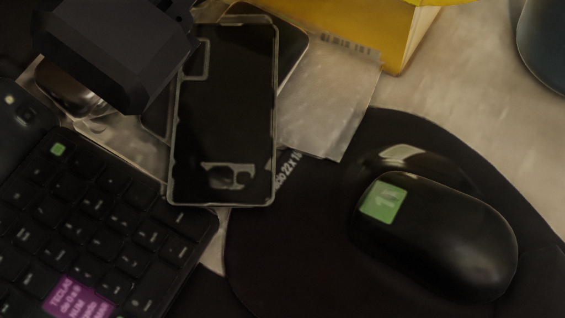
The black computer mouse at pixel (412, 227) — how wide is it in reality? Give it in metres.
0.060

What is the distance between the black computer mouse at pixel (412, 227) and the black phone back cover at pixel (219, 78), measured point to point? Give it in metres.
0.166

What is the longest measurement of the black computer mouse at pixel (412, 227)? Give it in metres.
0.101

